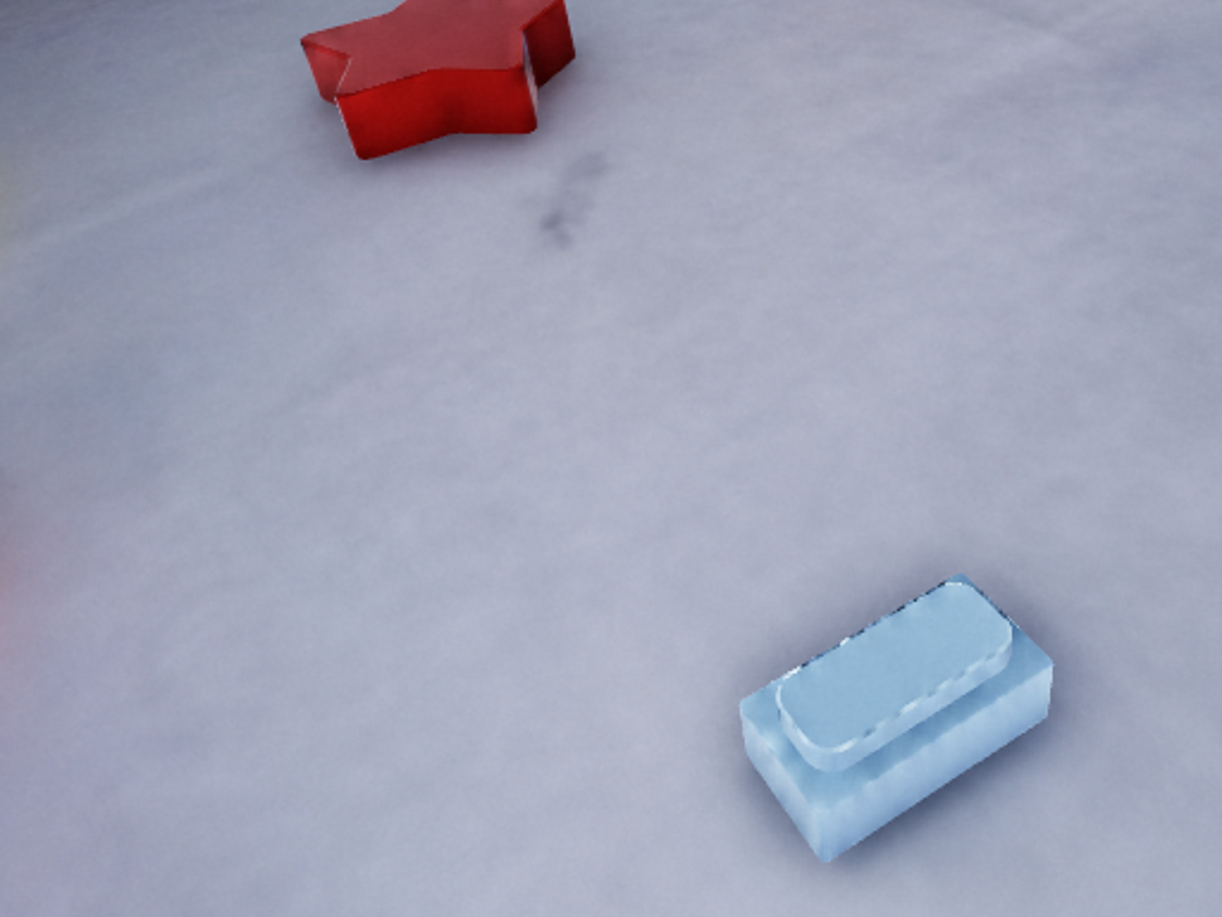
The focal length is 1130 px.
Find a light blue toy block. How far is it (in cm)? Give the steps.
Location: (865, 746)
Endpoints: (771, 790), (1018, 626)
Span in pixels = sqrt((1018 - 771)^2 + (790 - 626)^2) = 296 px
Actual span: about 3.2 cm
Distance from the camera = focal length * actual span / span in pixels = 1130 * 3.2 / 296 = 12.2 cm
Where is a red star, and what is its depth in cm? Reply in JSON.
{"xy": [397, 87], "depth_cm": 24.3}
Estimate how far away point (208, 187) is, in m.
0.249
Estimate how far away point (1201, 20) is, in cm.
25.7
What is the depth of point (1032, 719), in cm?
12.8
